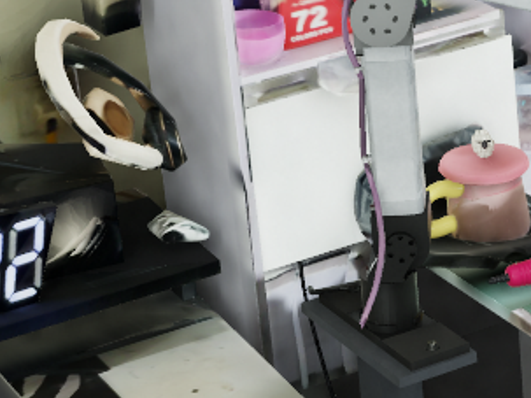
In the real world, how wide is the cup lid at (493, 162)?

0.11 metres

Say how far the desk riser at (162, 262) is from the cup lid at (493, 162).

0.42 metres

